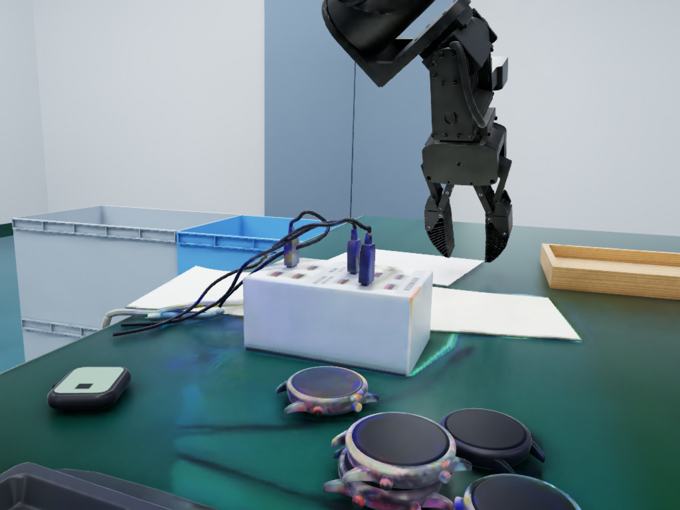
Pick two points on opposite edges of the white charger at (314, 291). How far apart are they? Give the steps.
Actual span ≈ 13.9 cm
Endpoints: (243, 280), (430, 311)
Apparent span = sqrt((430 - 243)^2 + (311 - 280)^2) = 190 px
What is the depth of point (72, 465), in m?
0.254
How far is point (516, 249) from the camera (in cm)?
84.7
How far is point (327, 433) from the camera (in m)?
0.289
